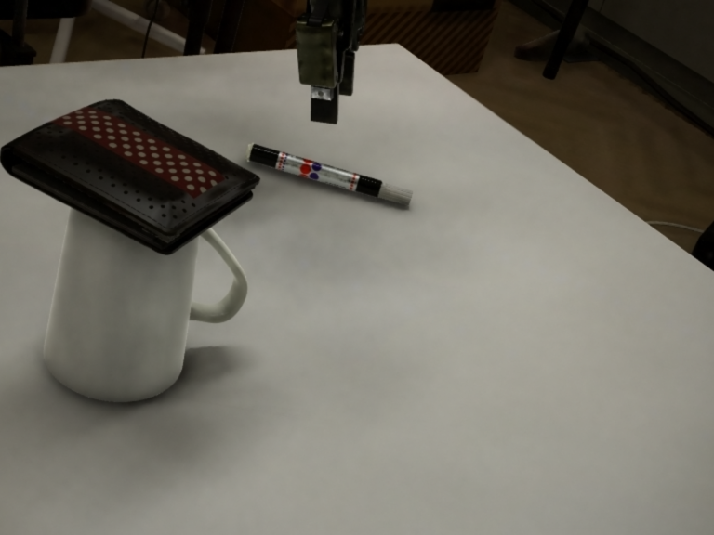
From the camera's viewpoint, the farther of point x=405, y=152 and the dark wallet at x=151, y=182 is point x=405, y=152.
Going straight from the white cup at x=97, y=345 to point x=338, y=170 covers 34.6 cm.
Of point x=146, y=188 and point x=289, y=460, the one with the larger depth is point x=289, y=460.
